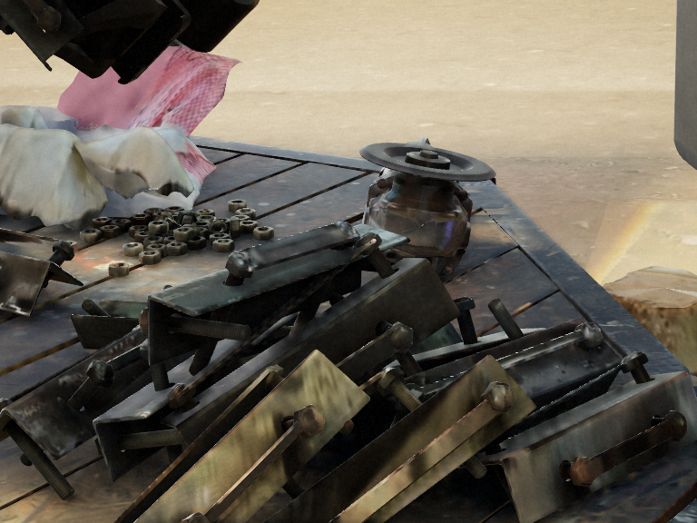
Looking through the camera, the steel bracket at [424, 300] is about 36.9 inches away.
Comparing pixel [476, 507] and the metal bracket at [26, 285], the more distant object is the metal bracket at [26, 285].
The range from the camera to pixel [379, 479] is 33.4 inches.
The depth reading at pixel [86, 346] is 43.9 inches.
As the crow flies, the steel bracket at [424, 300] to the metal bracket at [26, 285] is 13.1 inches.
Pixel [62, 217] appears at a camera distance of 53.2 inches.
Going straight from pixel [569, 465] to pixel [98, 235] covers 20.8 inches.
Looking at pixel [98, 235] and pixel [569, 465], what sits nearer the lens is pixel [569, 465].
